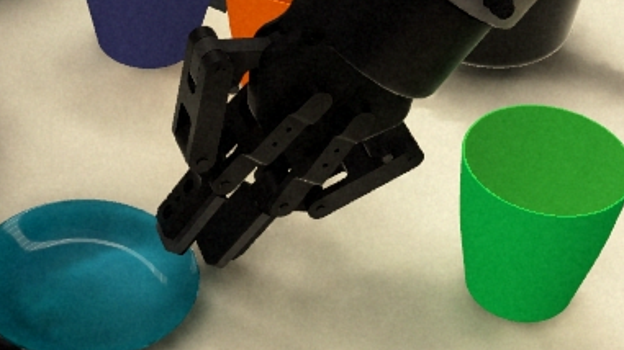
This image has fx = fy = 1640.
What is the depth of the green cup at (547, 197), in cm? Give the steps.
True span ~ 9.8 cm
Endpoints: (547, 106), (547, 318)
Span in pixels = 318 - 106 = 212 px
Distance = focal length * true span / span in pixels = 1640 * 9.8 / 212 = 75.8 cm
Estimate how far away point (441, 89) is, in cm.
88.4
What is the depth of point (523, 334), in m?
0.755
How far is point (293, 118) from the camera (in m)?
0.694
